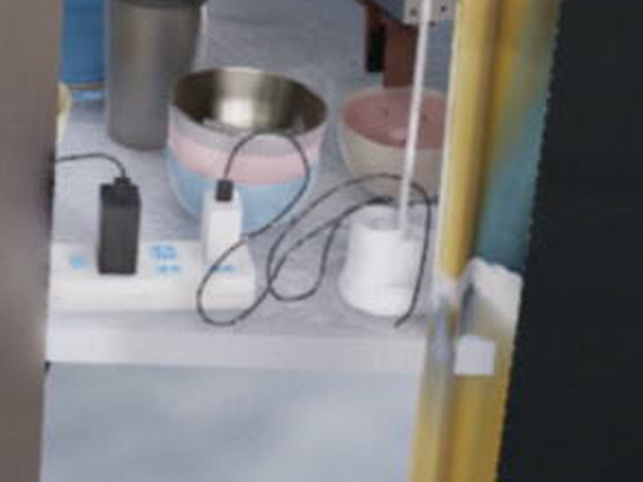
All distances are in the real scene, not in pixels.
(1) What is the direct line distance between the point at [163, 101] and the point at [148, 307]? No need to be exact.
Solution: 0.3 m.
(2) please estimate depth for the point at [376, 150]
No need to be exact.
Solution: 2.8 m.
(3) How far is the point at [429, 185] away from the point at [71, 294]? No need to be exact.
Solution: 0.3 m.
